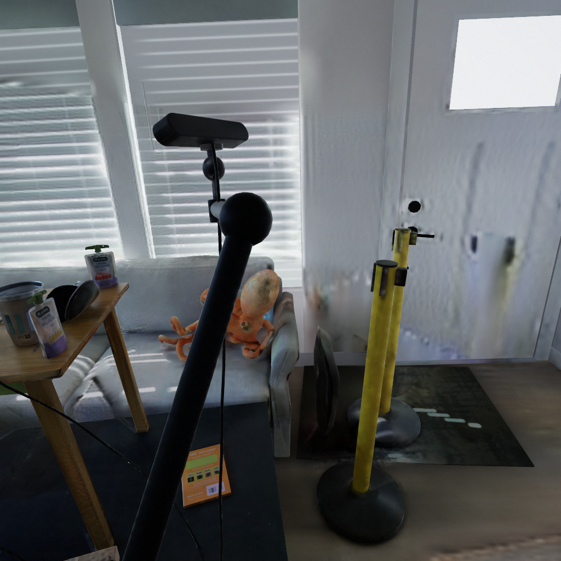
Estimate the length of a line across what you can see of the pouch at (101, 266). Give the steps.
Physical span: about 11.3 cm
Endpoints: (98, 252), (106, 288)
Span in the image = sqrt((106 - 98)^2 + (288 - 252)^2) = 37 px
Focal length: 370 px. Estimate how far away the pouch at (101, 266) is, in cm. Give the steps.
Depth = focal length * physical span / span in the image = 370 * 11.3 / 37 = 113.0 cm
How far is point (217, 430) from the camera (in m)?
1.278
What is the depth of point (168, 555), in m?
0.885
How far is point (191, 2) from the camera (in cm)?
172.5
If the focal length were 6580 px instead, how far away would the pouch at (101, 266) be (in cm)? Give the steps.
Depth = focal length * physical span / span in the image = 6580 * 11.3 / 37 = 2009.6 cm
